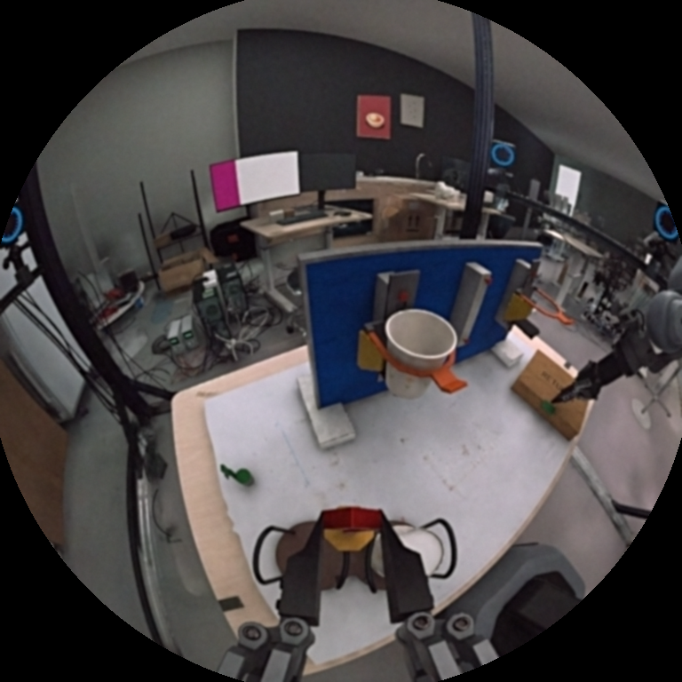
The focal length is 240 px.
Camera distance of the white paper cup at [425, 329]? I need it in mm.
265 millimeters
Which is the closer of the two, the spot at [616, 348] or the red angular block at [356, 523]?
the red angular block at [356, 523]
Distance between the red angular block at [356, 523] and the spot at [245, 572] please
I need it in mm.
328 millimeters
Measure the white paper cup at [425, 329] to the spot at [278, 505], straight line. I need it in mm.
319 millimeters
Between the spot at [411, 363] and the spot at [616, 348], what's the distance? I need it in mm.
384 millimeters
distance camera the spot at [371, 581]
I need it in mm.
138 millimeters
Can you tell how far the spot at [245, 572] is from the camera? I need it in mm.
221 millimeters
